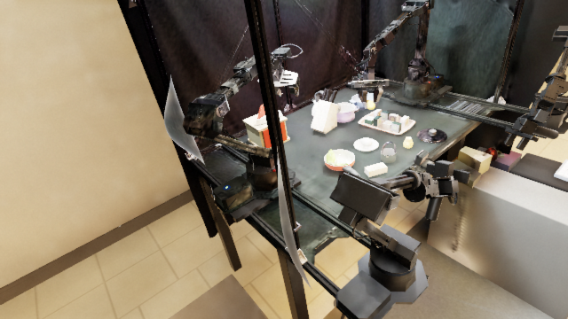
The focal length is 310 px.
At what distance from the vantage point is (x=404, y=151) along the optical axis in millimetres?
1200

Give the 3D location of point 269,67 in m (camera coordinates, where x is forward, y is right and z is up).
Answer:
(0.552, -0.026, 0.165)

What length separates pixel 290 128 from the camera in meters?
1.486

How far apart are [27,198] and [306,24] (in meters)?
1.772

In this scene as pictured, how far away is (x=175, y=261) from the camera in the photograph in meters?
1.879

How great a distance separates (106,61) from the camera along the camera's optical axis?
5.548 ft

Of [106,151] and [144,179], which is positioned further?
[144,179]

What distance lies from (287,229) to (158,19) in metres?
0.932

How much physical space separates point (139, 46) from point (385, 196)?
40.47 inches

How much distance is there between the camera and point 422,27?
135.7 centimetres

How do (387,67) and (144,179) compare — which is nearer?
(387,67)

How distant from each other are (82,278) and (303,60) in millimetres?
1842

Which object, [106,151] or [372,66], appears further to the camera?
[106,151]

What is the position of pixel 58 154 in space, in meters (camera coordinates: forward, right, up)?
(1.708, -1.259, 0.027)

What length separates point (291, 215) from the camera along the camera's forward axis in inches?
29.73

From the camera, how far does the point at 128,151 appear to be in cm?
193.8

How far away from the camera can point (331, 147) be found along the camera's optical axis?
1.295 metres
